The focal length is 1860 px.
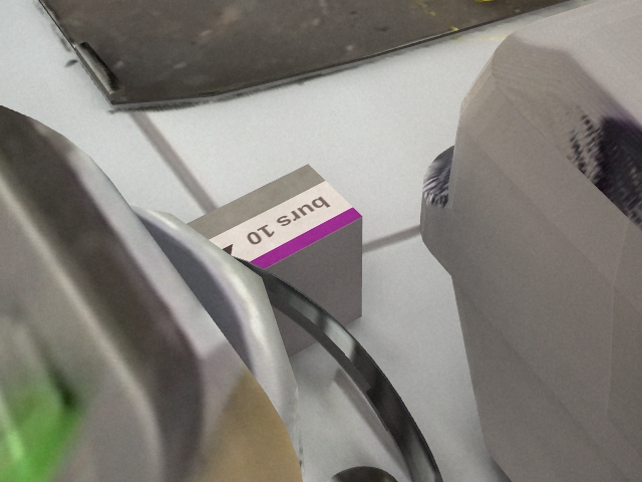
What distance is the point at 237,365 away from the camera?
13.36 inches

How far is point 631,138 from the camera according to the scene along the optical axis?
33.6 centimetres

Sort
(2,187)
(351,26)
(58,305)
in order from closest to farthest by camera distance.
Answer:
(58,305), (2,187), (351,26)

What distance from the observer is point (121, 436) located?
324 millimetres

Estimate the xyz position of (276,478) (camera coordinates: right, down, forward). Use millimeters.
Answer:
(-8, 40, 318)

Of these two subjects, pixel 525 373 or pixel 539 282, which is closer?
pixel 539 282

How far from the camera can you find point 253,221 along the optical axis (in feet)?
1.528

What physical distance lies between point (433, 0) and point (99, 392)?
11.82 inches

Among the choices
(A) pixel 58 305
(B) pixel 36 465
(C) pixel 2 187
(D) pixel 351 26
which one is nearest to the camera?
(B) pixel 36 465

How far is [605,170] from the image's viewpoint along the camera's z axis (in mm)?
334

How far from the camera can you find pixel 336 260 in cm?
46.9

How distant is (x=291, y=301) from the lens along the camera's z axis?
1.430 ft

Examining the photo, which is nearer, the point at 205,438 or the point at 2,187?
the point at 205,438

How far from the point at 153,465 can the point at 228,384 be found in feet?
0.079

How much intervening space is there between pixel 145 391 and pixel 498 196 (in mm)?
83

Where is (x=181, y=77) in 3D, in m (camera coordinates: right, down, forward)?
(-0.043, -0.050, 0.571)

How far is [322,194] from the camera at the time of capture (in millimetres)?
474

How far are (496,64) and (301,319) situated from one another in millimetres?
98

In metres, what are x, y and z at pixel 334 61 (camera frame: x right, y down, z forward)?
(0.004, -0.055, 0.577)

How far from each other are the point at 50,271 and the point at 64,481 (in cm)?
5.5

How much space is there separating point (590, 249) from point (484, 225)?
1.71 inches

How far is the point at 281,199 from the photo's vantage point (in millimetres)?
472

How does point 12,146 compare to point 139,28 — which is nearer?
point 12,146
